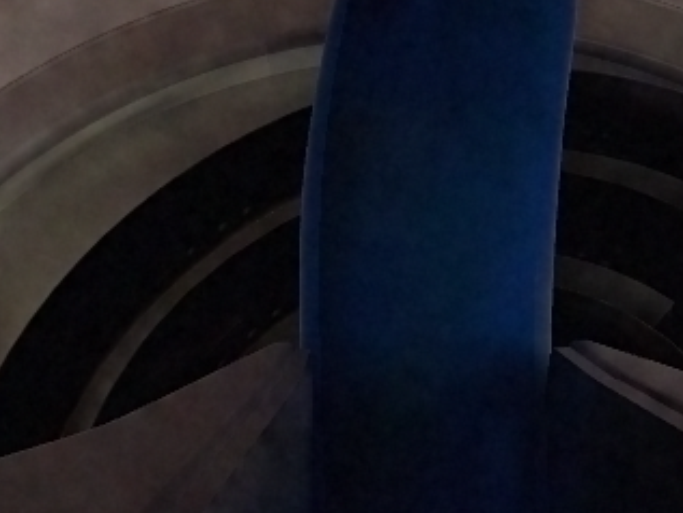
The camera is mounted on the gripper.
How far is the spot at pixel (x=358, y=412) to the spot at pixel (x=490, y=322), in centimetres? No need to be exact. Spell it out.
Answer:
One centimetre
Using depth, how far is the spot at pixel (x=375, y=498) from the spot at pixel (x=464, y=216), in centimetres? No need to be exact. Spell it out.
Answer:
Two centimetres
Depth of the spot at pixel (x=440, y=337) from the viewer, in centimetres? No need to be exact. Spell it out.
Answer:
Ten centimetres
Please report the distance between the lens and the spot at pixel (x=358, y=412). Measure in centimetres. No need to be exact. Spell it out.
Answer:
Ten centimetres
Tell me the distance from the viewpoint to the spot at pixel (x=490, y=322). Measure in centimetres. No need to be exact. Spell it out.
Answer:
Ten centimetres
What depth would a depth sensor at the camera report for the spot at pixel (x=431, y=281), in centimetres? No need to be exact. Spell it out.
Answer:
Ten centimetres
